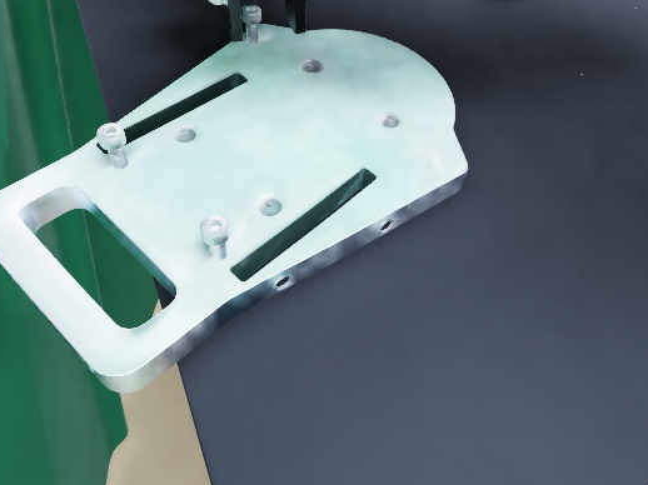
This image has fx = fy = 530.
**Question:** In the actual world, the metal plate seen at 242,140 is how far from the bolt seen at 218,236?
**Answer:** About 87mm.

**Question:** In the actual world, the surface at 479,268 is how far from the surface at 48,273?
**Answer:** About 216mm.

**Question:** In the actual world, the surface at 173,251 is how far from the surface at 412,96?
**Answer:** About 183mm.

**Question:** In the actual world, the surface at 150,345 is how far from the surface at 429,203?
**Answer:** About 168mm.

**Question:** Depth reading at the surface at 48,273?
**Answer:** It's about 259mm away.

